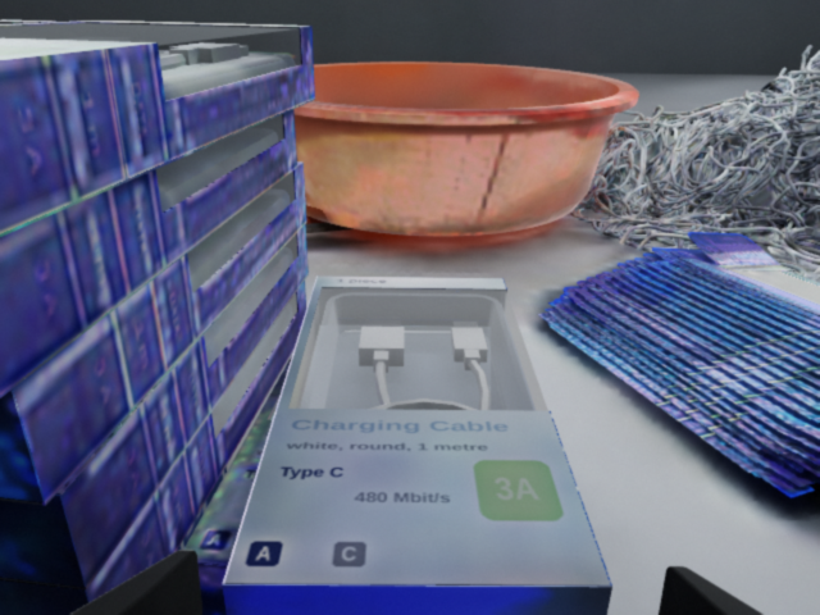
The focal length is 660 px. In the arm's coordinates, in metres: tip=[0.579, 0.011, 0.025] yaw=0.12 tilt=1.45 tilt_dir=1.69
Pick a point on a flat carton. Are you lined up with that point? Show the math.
Flat carton: at (769, 281)
Going straight down, the gripper lands: below the picture
Gap right in the picture ≈ 0.204 m
Gap up in the picture ≈ 0.286 m
Picture right, in the arm's axes = (cos(yaw), sin(yaw)) = (cos(0.12), sin(0.12)) = (0.993, 0.120)
Picture up, in the arm's axes = (-sin(yaw), cos(yaw)) = (-0.120, 0.993)
Move = gap right · picture right + gap up · picture up = 0.204 · (0.993, 0.120) + 0.286 · (-0.120, 0.993) = (0.168, 0.308) m
Goal = tip + move = (0.579, 0.011) + (0.168, 0.308) = (0.747, 0.319) m
Distance to move = √(0.168² + 0.308²) = 0.351 m
Lined up (within 0.02 m)? 0.351 ≥ 0.02, so no
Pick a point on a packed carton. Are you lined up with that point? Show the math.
Packed carton: at (99, 518)
Going straight down, the gripper lands: below the picture
Gap right in the picture ≈ -0.057 m
Gap up in the picture ≈ 0.008 m
Picture right, in the arm's axes = (cos(yaw), sin(yaw)) = (cos(0.12), sin(0.12)) = (0.993, 0.120)
Picture up, in the arm's axes = (-sin(yaw), cos(yaw)) = (-0.120, 0.993)
Move = gap right · picture right + gap up · picture up = -0.057 · (0.993, 0.120) + 0.008 · (-0.120, 0.993) = (-0.058, 0.001) m
Goal = tip + move = (0.579, 0.011) + (-0.058, 0.001) = (0.521, 0.012) m
Distance to move = √((-0.058)² + 0.001²) = 0.058 m
Lined up (within 0.02 m)? 0.058 ≥ 0.02, so no
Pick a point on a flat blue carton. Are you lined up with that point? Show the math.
Flat blue carton: at (634, 311)
Going straight down, the gripper lands: below the picture
Gap right in the picture ≈ 0.119 m
Gap up in the picture ≈ 0.262 m
Picture right, in the arm's axes = (cos(yaw), sin(yaw)) = (cos(0.12), sin(0.12)) = (0.993, 0.120)
Picture up, in the arm's axes = (-sin(yaw), cos(yaw)) = (-0.120, 0.993)
Move = gap right · picture right + gap up · picture up = 0.119 · (0.993, 0.120) + 0.262 · (-0.120, 0.993) = (0.087, 0.274) m
Goal = tip + move = (0.579, 0.011) + (0.087, 0.274) = (0.666, 0.285) m
Distance to move = √(0.087² + 0.274²) = 0.287 m
Lined up (within 0.02 m)? 0.287 ≥ 0.02, so no
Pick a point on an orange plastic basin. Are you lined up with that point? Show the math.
Orange plastic basin: at (467, 136)
Going straight down, the gripper lands: below the picture
Gap right in the picture ≈ 0.026 m
Gap up in the picture ≈ 0.379 m
Picture right, in the arm's axes = (cos(yaw), sin(yaw)) = (cos(0.12), sin(0.12)) = (0.993, 0.120)
Picture up, in the arm's axes = (-sin(yaw), cos(yaw)) = (-0.120, 0.993)
Move = gap right · picture right + gap up · picture up = 0.026 · (0.993, 0.120) + 0.379 · (-0.120, 0.993) = (-0.020, 0.379) m
Goal = tip + move = (0.579, 0.011) + (-0.020, 0.379) = (0.559, 0.390) m
Distance to move = √((-0.020)² + 0.379²) = 0.380 m
Lined up (within 0.02 m)? 0.380 ≥ 0.02, so no
